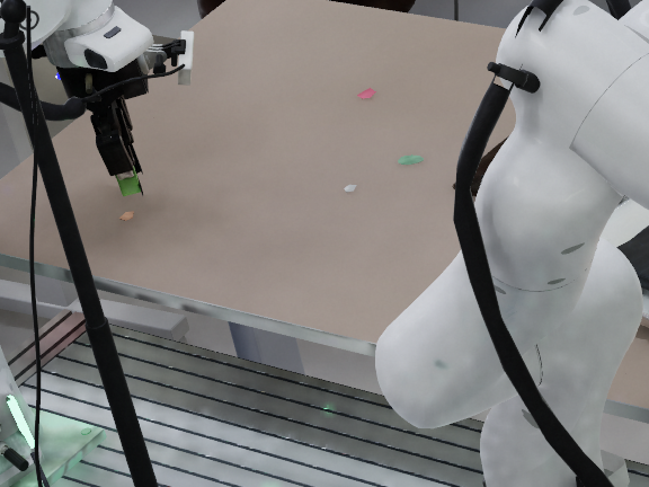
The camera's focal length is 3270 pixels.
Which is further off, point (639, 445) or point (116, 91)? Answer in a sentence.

Seen from the camera, of point (639, 445) and point (116, 91) the further one is point (639, 445).

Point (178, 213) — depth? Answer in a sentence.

The camera's distance to point (178, 213) comes out to 12.2 ft.

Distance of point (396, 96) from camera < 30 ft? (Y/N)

Y.

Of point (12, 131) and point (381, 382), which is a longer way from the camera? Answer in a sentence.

Of the pair point (12, 131) and point (381, 382), the one farther out is point (12, 131).

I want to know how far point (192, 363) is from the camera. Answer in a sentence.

In camera coordinates, point (192, 363) has a depth of 12.2 ft.

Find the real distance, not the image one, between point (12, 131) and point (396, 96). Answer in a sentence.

In the real scene, point (12, 131) and point (396, 96) are separated by 4.4 ft, point to point.

